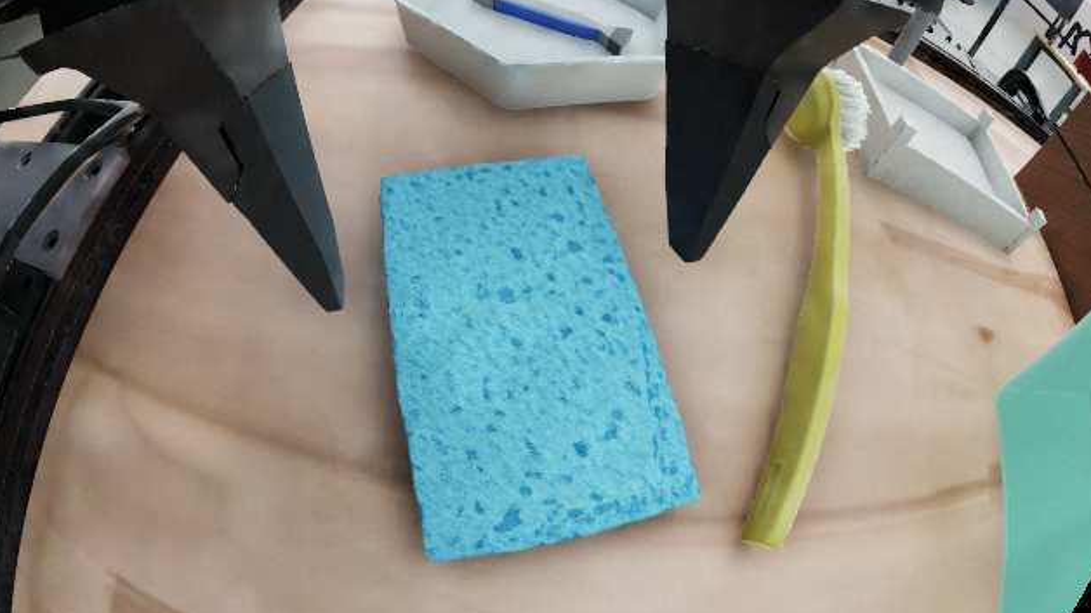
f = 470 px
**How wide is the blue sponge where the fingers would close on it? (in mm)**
62 mm wide.

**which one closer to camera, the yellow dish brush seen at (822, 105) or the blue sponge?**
The blue sponge is closer to the camera.

